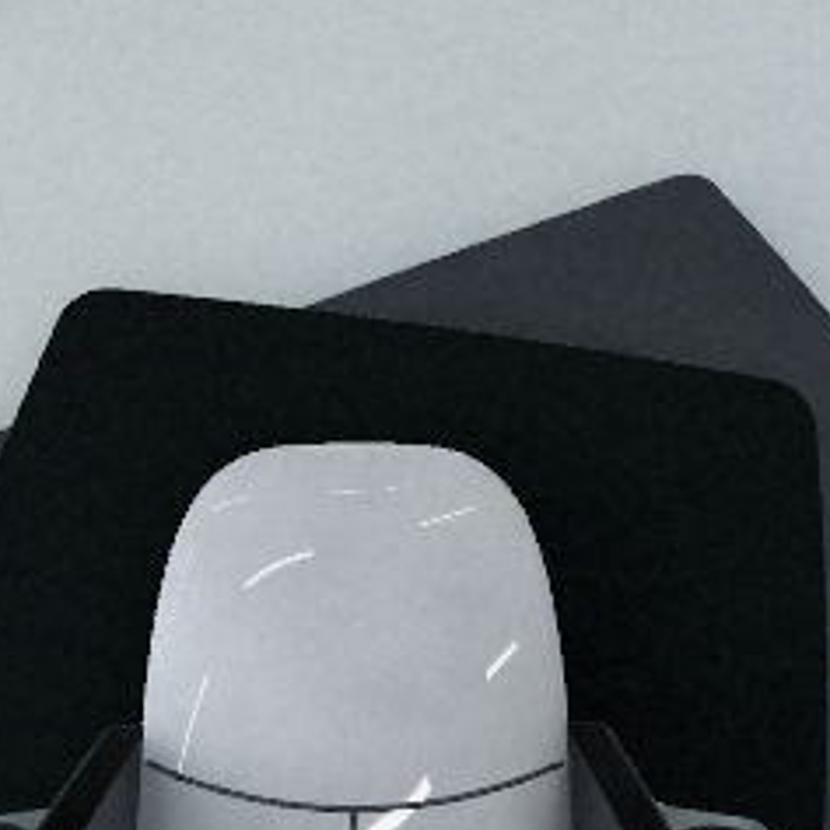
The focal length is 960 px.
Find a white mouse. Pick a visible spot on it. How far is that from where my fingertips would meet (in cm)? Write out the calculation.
Where the fingertips would meet: at (356, 777), depth ~ 13.5 cm
White mouse: at (302, 712), depth ~ 11.9 cm
Forward = object depth - fingertip depth = 11.9 - 13.5 = -1.6 cm
Right of the fingertips ~ -0.6 cm
Down from the fingertips ~ -1.4 cm
Total distance = sqrt(forward**2 + right**2 + down**2) = sqrt((-1.6)**2 + (-0.6)**2 + (-1.4)**2) = 2.2 cm
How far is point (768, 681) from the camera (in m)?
0.162
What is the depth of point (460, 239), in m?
0.238
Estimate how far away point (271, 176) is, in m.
0.250
